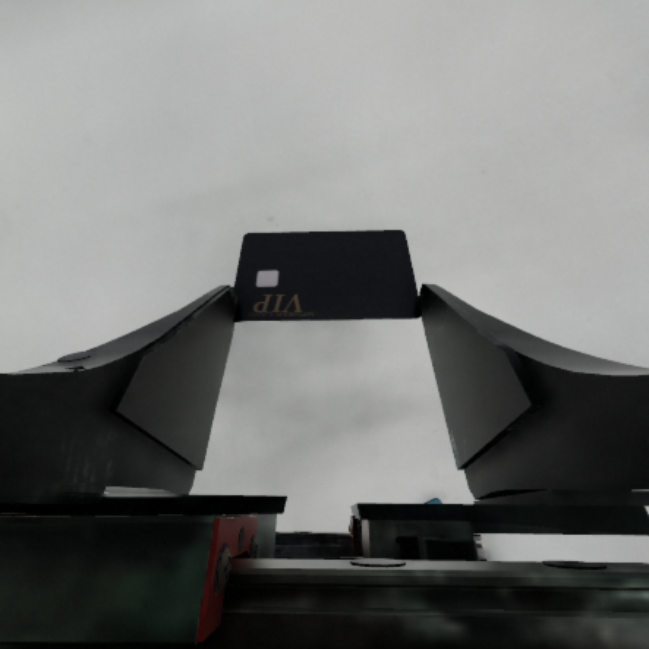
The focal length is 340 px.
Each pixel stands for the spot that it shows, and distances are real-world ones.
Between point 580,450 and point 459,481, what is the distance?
20.5cm

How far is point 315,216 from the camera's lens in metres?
0.261

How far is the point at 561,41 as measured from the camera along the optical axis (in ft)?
0.827

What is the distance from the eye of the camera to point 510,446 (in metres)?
0.093

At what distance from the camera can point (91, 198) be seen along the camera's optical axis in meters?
0.272

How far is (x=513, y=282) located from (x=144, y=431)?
9.94 inches

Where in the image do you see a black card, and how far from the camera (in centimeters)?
(369, 267), 16.5 centimeters

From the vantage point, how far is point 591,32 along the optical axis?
0.823ft

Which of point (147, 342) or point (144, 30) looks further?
point (144, 30)

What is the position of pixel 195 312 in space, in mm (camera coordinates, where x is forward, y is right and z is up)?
(117, -43, 6)

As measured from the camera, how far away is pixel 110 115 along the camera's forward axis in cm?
27.3

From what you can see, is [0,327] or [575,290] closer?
[575,290]

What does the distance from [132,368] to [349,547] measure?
76 millimetres

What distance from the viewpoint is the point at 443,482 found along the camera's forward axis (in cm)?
25.2

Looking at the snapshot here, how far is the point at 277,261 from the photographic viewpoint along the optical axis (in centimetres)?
16.8

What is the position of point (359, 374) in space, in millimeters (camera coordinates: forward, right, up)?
(257, 26, -30)

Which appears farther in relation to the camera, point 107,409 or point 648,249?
point 648,249

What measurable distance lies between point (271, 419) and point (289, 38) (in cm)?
31.6
